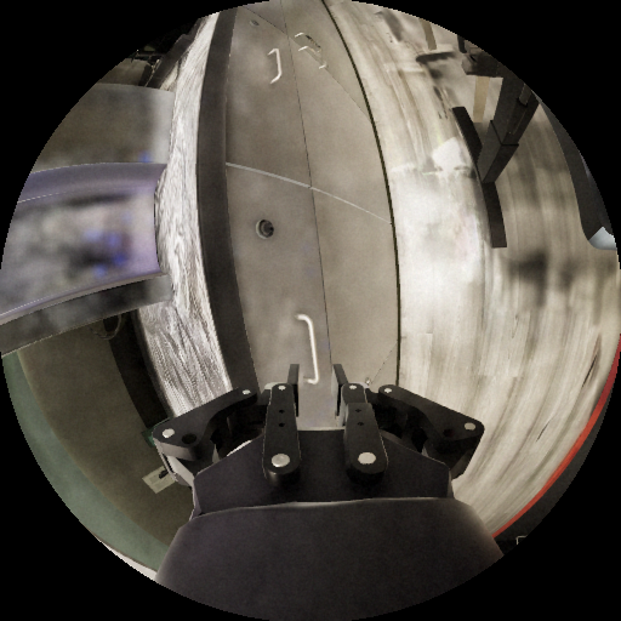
**Question:** Would you say the cupboard at pixel (364, 292) is left or right of the gripper?
**Answer:** right

**Question:** Give me the fingertip distance to point (320, 199). Use m.
**Answer:** about 0.300 metres

**Question:** offset fingertips→point (201, 226), gripper frame, all three axes
Use m.
**Answer:** left by 0.099 metres, then up by 0.121 metres, then forward by 0.021 metres

**Question:** What's the straight-line gap from fingertip to point (272, 126) (m)?
**Answer:** about 0.326 metres

**Question:** The cupboard at pixel (364, 292) is how far from the camera (m)?
**Answer:** about 0.509 metres

**Question:** In the tool frame, what's the up-or-down component of the offset to the cupboard at pixel (364, 292) from the tool axis (m)?
**Answer:** up by 0.051 metres

